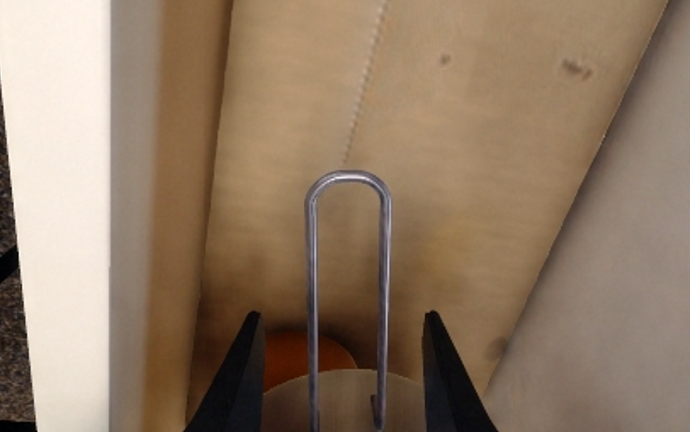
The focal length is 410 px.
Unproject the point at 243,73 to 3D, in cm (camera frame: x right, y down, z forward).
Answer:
(-3.2, -4.6, 12.8)

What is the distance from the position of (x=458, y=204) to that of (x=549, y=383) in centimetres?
8.3

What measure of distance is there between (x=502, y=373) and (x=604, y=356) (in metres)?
0.065

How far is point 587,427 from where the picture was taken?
0.147m

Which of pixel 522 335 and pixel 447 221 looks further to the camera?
pixel 522 335

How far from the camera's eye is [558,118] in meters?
0.149

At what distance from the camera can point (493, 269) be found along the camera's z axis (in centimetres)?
17.9

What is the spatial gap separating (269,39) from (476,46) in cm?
6.9

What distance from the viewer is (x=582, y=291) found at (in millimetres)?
158

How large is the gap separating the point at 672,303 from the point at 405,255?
8.9cm

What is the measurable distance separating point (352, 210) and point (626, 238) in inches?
3.86

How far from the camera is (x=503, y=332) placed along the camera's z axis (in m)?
0.197

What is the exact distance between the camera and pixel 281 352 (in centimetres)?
16.6

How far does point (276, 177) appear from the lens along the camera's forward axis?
14.8cm

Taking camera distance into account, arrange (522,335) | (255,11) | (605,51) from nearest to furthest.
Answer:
(255,11) < (605,51) < (522,335)

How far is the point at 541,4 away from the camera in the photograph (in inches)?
5.11

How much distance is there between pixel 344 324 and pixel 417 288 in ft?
0.120

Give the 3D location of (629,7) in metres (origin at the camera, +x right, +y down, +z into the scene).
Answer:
(0.098, -0.072, 0.135)

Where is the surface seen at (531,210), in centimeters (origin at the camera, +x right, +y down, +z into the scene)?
(7.7, -0.3, 16.7)

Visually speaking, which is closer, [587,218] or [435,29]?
[435,29]

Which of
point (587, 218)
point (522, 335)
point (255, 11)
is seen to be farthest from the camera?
point (522, 335)

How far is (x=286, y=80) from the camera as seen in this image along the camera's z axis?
131 mm

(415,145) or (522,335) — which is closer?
(415,145)
